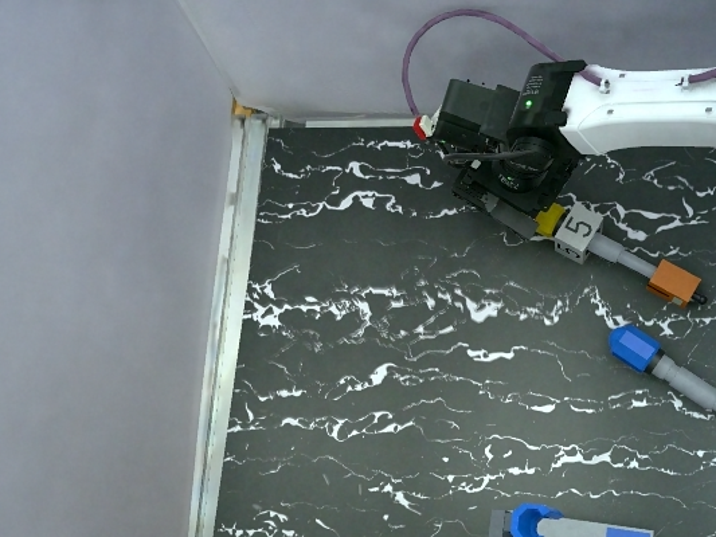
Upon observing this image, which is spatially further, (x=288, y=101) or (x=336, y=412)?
(x=288, y=101)

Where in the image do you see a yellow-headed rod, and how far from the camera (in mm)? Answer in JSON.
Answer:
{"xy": [615, 253], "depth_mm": 1082}

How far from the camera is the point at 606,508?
1026 millimetres

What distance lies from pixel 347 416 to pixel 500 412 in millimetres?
175

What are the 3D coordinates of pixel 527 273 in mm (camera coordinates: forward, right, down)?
(1131, 196, 5)

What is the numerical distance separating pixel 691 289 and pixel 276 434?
0.49 meters

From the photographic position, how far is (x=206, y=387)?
119.3cm

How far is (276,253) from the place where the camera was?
3.971 ft

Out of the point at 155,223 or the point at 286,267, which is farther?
the point at 286,267

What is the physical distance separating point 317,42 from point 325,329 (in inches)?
13.10

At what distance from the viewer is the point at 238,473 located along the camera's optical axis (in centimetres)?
112.7

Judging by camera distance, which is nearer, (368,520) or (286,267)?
(368,520)

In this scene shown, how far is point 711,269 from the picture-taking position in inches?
42.75

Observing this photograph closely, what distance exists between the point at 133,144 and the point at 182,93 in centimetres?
15.0

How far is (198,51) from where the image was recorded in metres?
1.17

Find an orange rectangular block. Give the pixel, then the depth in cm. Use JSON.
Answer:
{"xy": [677, 289], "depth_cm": 105.5}

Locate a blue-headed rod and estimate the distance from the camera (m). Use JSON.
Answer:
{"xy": [649, 357], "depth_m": 1.033}

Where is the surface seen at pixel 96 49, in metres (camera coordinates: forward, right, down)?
(0.911, -0.241, -0.203)

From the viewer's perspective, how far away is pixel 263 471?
1121mm

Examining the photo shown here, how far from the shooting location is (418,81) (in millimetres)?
1153
